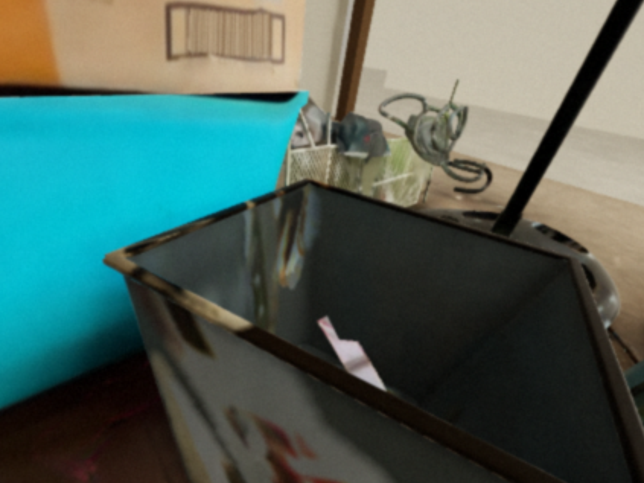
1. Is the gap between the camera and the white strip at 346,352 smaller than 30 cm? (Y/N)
N
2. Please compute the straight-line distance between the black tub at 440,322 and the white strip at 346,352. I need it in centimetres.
12.2 cm
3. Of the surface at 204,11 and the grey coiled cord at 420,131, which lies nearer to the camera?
The surface at 204,11
